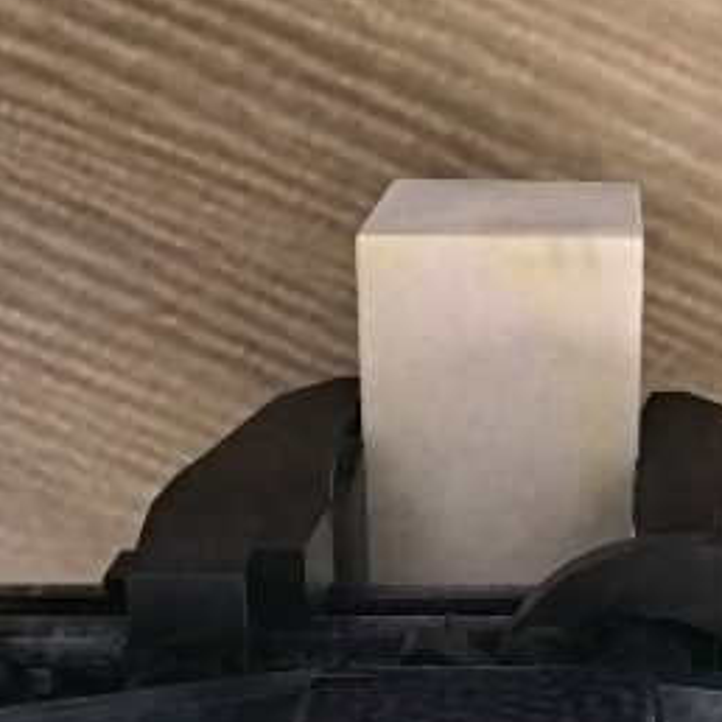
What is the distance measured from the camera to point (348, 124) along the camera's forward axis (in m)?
0.21

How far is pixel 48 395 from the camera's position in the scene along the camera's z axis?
232 millimetres

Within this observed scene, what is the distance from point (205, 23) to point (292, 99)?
0.02 m

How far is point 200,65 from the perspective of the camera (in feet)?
0.69

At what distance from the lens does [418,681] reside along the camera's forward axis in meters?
0.11

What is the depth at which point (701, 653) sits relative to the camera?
130mm

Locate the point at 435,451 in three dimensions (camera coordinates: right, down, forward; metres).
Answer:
(0.008, 0.010, 0.158)

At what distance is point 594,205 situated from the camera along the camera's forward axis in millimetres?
161

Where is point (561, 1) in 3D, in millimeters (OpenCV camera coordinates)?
(28, -51, 200)

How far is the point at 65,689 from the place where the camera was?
141 millimetres

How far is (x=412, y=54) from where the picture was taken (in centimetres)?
20.6

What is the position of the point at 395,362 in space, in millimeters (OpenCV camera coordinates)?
(4, 0, 155)

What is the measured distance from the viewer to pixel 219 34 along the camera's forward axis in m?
0.21
